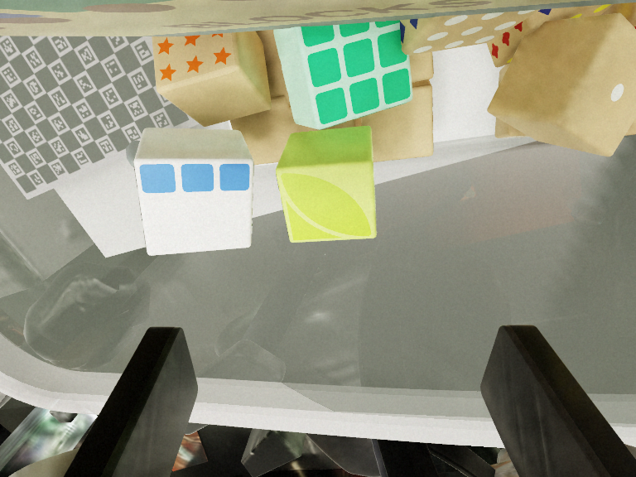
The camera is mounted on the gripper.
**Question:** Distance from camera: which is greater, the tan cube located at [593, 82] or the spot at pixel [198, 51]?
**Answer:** The spot at pixel [198, 51]

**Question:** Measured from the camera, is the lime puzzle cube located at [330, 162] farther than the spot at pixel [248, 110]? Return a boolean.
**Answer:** False

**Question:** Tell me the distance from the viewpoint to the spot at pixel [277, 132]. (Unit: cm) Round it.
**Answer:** ~30 centimeters

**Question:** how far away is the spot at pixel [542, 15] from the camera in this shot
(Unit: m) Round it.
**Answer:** ~0.21 meters

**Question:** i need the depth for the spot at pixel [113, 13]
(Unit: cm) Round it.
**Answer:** ~9 centimeters

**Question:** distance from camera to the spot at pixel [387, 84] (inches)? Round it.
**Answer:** ~8 inches

